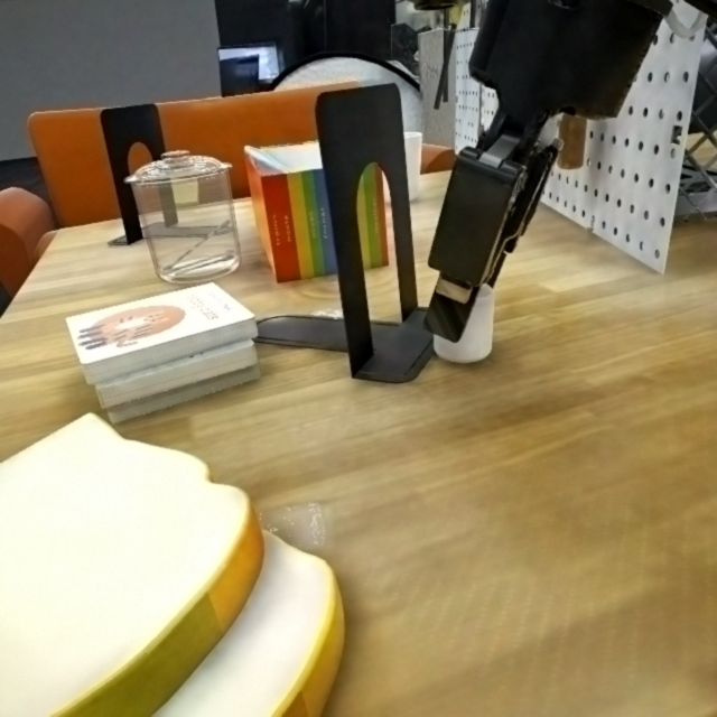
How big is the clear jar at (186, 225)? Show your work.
Real size: about 9.2 cm
Edges: (180, 180), (195, 282)
Size in the image = sqrt((195 - 180)^2 + (282 - 180)^2) = 103 px
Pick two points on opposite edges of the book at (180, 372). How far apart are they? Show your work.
Real size: about 8.8 cm
Edges: (98, 396), (255, 351)
Size in the image = sqrt((255 - 98)^2 + (396 - 351)^2) = 163 px
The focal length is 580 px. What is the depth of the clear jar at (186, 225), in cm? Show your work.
Distance from the camera = focal length * real size / size in the image = 580 * 9.2 / 103 = 51.8 cm
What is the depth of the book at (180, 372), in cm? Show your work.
Distance from the camera = focal length * real size / size in the image = 580 * 8.8 / 163 = 31.3 cm
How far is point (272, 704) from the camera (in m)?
0.148
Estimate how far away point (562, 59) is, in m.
0.242
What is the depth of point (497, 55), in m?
0.255
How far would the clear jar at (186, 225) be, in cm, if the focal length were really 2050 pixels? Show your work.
Distance from the camera = focal length * real size / size in the image = 2050 * 9.2 / 103 = 183.1 cm
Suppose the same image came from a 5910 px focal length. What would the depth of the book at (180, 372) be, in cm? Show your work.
Distance from the camera = focal length * real size / size in the image = 5910 * 8.8 / 163 = 319.1 cm
